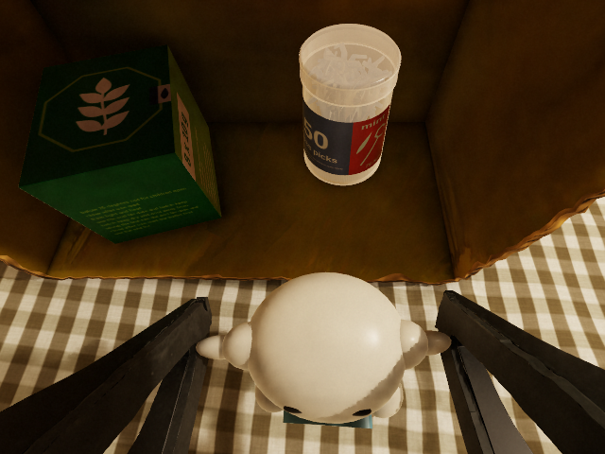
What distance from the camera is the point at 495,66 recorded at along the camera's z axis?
146 mm

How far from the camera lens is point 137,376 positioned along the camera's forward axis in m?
0.062

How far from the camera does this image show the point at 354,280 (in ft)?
0.279

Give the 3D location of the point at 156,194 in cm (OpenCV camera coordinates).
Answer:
(-8.7, -1.9, 18.4)

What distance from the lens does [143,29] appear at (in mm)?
207

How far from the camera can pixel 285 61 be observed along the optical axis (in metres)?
0.217

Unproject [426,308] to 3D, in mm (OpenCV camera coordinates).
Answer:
(83, 54, 190)

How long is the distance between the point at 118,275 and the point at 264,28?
0.641ft

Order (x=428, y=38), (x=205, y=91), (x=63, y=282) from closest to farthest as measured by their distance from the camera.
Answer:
(x=428, y=38) < (x=63, y=282) < (x=205, y=91)

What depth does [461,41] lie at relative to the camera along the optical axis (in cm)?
18.5

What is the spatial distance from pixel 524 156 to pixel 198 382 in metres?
0.154

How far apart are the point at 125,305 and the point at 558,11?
10.80 inches

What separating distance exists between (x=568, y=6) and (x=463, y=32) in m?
0.093

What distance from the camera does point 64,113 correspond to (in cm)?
17.7

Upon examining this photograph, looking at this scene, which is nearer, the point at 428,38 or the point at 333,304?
the point at 333,304

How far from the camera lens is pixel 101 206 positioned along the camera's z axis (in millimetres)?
183

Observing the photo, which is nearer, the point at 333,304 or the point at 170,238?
the point at 333,304
